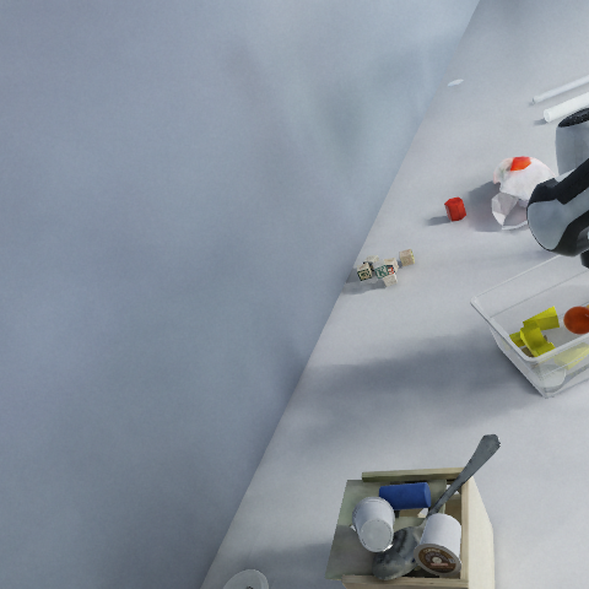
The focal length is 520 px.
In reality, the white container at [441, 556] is 0.046 m wide.
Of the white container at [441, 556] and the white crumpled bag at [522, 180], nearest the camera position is the white container.
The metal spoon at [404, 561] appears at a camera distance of 0.576 m.
